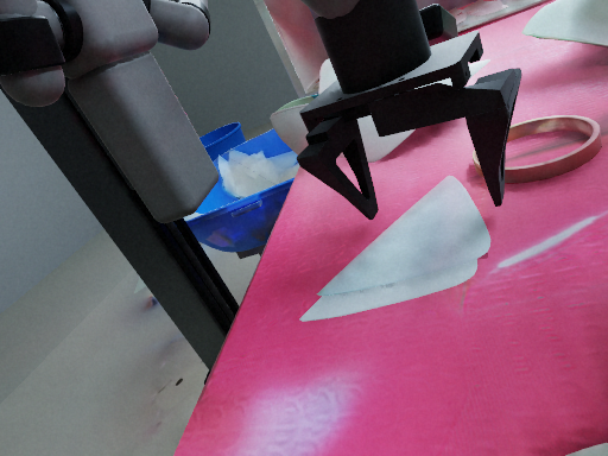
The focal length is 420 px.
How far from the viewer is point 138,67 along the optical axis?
2.350 feet

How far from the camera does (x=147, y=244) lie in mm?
846

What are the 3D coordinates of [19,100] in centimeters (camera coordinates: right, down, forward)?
(-39.2, -17.6, 57.5)

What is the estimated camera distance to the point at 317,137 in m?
0.29

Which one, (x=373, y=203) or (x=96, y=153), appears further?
(x=96, y=153)

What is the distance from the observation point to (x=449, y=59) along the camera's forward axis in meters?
0.22

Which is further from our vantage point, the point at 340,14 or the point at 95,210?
the point at 95,210

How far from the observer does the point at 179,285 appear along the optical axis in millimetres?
893

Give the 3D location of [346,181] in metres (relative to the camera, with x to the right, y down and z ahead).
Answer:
(0.030, -0.034, 0.299)

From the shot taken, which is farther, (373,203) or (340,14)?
(373,203)

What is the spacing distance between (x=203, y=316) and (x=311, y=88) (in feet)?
1.90

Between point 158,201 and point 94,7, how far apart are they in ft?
1.02

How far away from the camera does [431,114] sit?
0.23 meters

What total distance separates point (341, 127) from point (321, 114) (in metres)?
0.05

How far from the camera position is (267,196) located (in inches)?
38.15

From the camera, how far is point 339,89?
276 mm

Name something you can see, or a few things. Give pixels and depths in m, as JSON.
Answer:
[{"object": "offcuts", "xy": [271, 165], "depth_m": 1.471}]

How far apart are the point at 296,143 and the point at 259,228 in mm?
548
